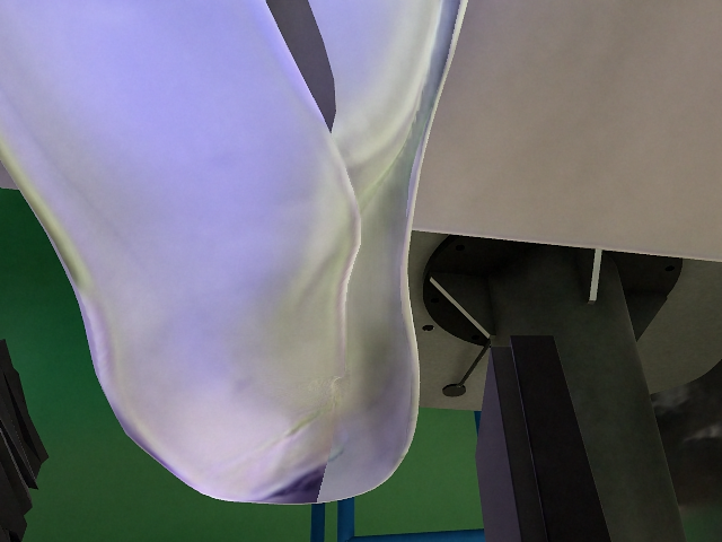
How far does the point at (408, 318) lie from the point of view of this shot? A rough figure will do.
Around 19 cm.
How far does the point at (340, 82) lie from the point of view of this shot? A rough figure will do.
Around 14 cm.
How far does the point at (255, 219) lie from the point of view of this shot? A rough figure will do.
Around 16 cm.
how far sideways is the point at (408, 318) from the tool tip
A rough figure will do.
3 cm to the right to line up with the point at (408, 318).
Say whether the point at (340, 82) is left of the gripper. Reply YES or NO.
NO
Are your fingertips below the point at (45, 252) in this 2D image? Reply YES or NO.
YES.
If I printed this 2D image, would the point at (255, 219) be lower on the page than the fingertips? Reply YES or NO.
NO.
